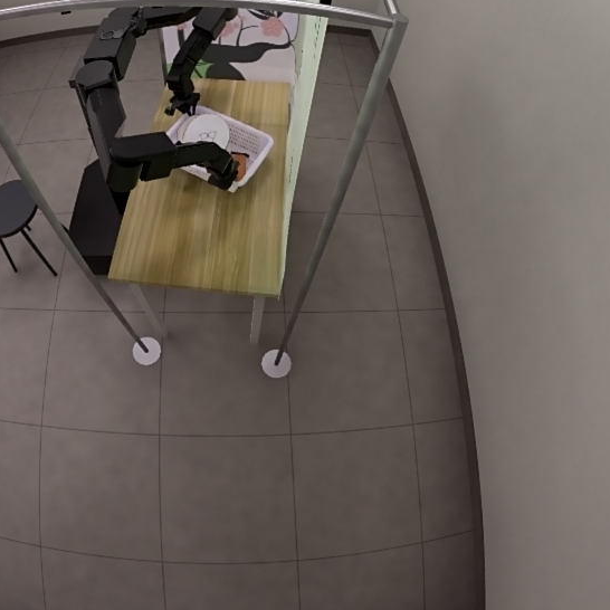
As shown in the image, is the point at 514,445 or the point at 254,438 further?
the point at 254,438

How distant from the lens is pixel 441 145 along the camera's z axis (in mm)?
2129

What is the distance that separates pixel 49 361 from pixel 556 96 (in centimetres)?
249.9

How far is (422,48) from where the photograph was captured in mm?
2183

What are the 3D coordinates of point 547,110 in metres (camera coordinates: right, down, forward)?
(0.935, -0.712, 1.250)

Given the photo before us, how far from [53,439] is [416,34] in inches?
124.49

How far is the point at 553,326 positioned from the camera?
4.419ft

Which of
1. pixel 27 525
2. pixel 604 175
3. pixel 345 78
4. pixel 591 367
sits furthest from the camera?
pixel 345 78

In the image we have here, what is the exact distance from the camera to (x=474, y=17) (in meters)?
1.58

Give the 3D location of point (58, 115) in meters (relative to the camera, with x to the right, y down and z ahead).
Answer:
(-1.733, -1.310, 2.316)

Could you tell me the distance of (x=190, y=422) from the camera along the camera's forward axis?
1.78 meters

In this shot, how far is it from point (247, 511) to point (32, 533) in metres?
1.05

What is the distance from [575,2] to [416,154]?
155.2 cm

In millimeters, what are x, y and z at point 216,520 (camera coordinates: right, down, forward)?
(-380, 962, 1636)

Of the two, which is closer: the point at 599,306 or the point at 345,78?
the point at 599,306

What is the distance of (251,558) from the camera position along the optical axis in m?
1.59

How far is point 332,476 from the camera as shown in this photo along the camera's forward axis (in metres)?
1.79

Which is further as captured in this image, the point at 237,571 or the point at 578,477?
the point at 237,571

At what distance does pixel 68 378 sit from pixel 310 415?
3.853ft

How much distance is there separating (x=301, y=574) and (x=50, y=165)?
2691 mm

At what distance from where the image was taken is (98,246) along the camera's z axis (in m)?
1.76

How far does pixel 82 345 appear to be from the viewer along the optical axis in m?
1.82

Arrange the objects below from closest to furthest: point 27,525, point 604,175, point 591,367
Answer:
point 604,175, point 591,367, point 27,525
